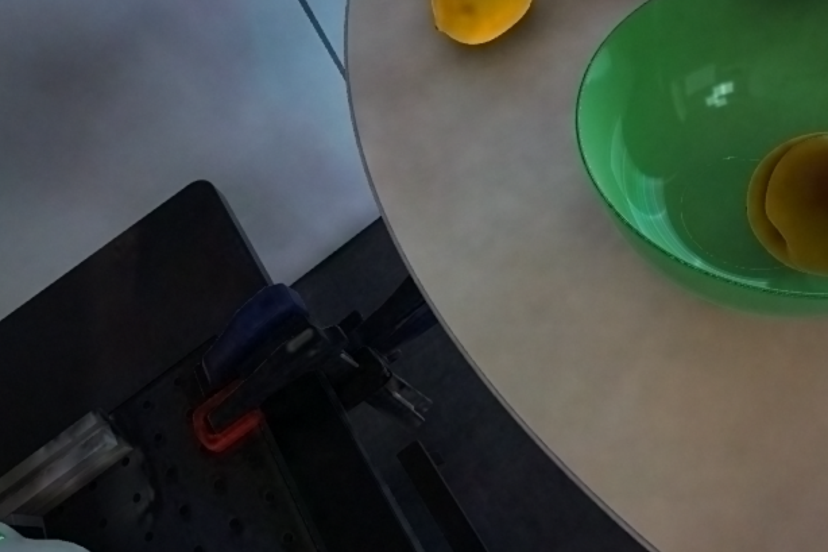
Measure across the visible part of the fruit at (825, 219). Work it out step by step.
Physical size: about 5.8 cm
Edges: (825, 132), (825, 276)
Size in pixels = 276 - 132 = 144 px
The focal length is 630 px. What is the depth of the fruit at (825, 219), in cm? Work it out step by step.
Distance = focal length * physical size / size in pixels = 630 * 5.8 / 144 = 25.4 cm
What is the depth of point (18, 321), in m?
0.514
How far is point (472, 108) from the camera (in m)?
0.388
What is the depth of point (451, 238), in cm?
35.0
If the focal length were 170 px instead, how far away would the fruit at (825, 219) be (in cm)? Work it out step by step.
Distance = focal length * physical size / size in pixels = 170 * 5.8 / 144 = 6.8 cm
